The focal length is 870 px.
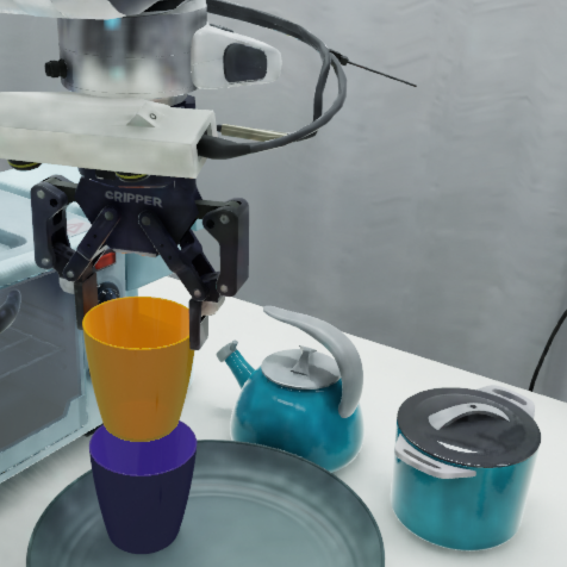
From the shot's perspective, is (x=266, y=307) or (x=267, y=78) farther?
(x=266, y=307)

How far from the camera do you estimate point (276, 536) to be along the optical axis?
675 mm

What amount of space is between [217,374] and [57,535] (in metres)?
0.298

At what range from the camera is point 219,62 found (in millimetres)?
517

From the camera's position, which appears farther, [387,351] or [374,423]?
[387,351]

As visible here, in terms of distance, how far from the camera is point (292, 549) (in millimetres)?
662

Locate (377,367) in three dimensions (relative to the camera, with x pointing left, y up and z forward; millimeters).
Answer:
(-101, -91, 943)

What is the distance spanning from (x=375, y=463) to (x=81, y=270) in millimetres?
339

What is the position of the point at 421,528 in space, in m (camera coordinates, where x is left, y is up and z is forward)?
(-0.107, -0.191, 0.681)

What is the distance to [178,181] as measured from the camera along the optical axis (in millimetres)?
534

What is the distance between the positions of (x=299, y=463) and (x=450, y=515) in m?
0.129

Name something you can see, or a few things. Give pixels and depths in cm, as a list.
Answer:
- cookware (486, 428): 67.4 cm
- teal kettle (319, 423): 74.3 cm
- teal pot (435, 505): 66.5 cm
- orange cup (126, 356): 56.5 cm

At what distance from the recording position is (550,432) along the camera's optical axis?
0.841 m

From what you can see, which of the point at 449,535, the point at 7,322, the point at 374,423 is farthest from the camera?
the point at 374,423

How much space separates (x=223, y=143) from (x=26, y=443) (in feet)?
1.191

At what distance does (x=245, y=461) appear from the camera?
73.3cm

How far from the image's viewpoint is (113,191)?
0.553 metres

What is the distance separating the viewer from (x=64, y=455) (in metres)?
0.768
